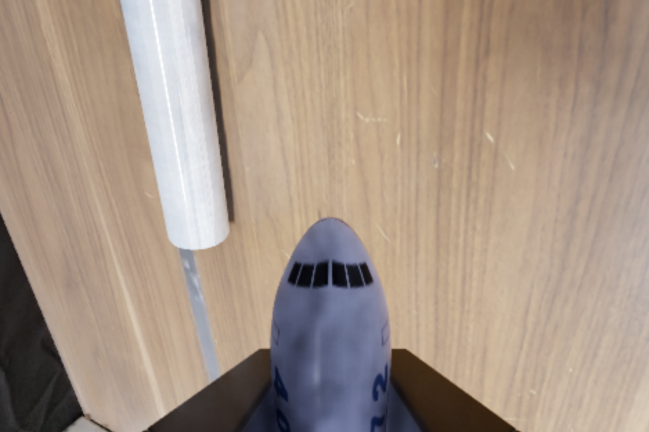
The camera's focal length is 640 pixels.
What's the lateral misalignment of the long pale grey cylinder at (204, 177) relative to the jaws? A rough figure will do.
8 centimetres to the left, roughly.

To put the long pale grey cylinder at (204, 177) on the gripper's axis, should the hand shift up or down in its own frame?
You'd move down.

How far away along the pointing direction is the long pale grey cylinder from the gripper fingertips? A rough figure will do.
Looks like 32 centimetres.

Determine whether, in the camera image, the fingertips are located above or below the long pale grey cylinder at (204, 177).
In the camera image, the fingertips are below the long pale grey cylinder at (204, 177).

